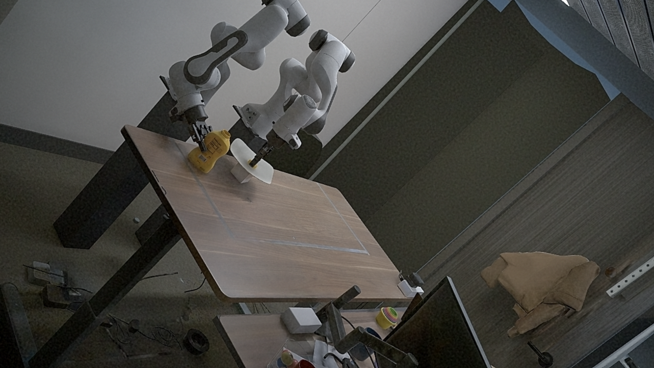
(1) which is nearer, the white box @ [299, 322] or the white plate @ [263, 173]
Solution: The white box
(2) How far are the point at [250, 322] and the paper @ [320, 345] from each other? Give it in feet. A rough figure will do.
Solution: 1 ft
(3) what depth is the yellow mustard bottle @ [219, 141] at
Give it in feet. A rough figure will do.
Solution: 8 ft
